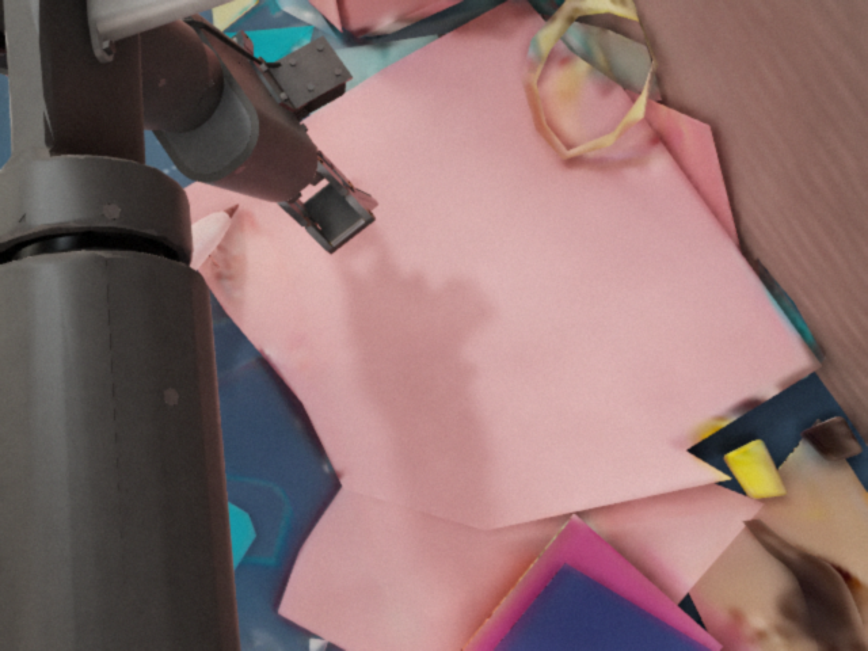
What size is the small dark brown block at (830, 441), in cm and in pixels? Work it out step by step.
True size ≈ 2.6 cm
Edges: (821, 423), (840, 459)
Apparent size = √((840 − 821)² + (459 − 423)²) = 41 px
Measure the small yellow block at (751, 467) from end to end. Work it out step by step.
True size ≈ 3.7 cm
Edges: (741, 446), (767, 497)
Apparent size = √((767 − 741)² + (497 − 446)²) = 57 px
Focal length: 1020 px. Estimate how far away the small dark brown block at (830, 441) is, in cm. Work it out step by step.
Depth = focal length × true size ÷ apparent size = 1020 × 2.6 ÷ 41 = 64.7 cm
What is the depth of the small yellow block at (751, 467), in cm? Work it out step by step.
Depth = focal length × true size ÷ apparent size = 1020 × 3.7 ÷ 57 = 66.2 cm
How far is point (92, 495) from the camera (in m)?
0.22
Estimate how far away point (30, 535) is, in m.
0.22
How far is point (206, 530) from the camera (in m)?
0.23
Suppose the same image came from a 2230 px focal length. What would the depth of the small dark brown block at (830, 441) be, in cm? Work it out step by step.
Depth = focal length × true size ÷ apparent size = 2230 × 2.6 ÷ 41 = 141.4 cm
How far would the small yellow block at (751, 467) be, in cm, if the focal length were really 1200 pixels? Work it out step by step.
Depth = focal length × true size ÷ apparent size = 1200 × 3.7 ÷ 57 = 77.9 cm
